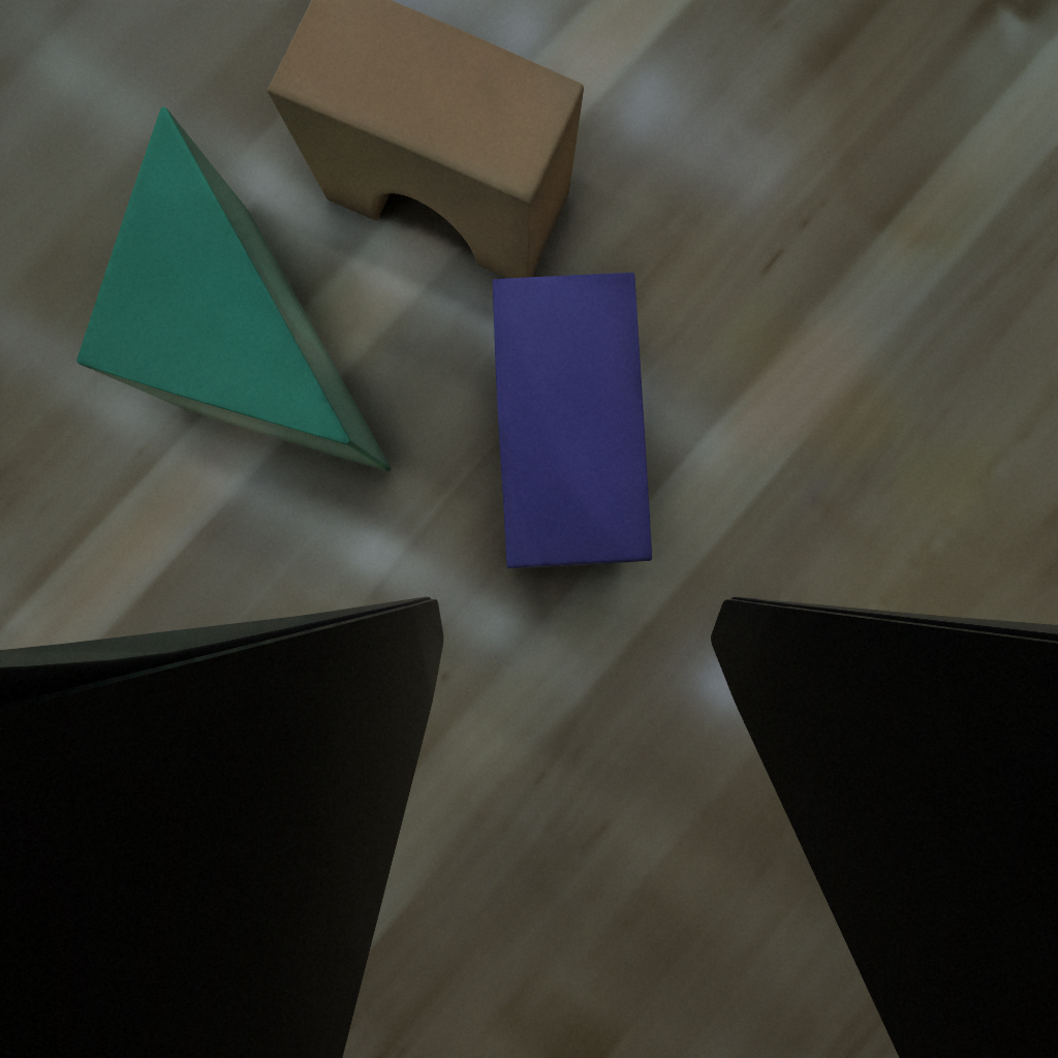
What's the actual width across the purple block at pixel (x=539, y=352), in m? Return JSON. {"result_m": 0.037}
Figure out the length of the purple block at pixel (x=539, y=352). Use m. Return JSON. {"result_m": 0.075}
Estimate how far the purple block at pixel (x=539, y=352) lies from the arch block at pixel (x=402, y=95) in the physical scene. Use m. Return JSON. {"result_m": 0.078}
